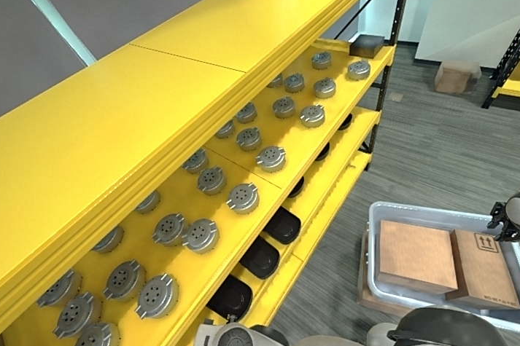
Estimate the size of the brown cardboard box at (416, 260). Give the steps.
Real size ≈ 31.3 cm
Endpoints: (412, 289), (422, 226)
Apparent size = √((422 - 412)² + (289 - 226)²) = 64 px
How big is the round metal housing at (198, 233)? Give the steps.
Real size ≈ 9.6 cm
Endpoints: (189, 226), (215, 246)
Apparent size = √((215 - 189)² + (246 - 226)²) = 33 px
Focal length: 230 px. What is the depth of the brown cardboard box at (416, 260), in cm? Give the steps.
Depth = focal length × real size / apparent size = 230 × 31.3 / 64 = 112.5 cm
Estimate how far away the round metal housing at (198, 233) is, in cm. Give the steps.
Depth = focal length × real size / apparent size = 230 × 9.6 / 33 = 66.9 cm
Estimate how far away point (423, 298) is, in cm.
115.9
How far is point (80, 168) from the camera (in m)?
0.352
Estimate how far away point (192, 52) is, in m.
0.536
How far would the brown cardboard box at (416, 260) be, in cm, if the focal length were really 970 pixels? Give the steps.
Depth = focal length × real size / apparent size = 970 × 31.3 / 64 = 474.4 cm
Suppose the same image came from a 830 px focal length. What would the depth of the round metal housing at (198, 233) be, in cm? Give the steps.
Depth = focal length × real size / apparent size = 830 × 9.6 / 33 = 241.5 cm
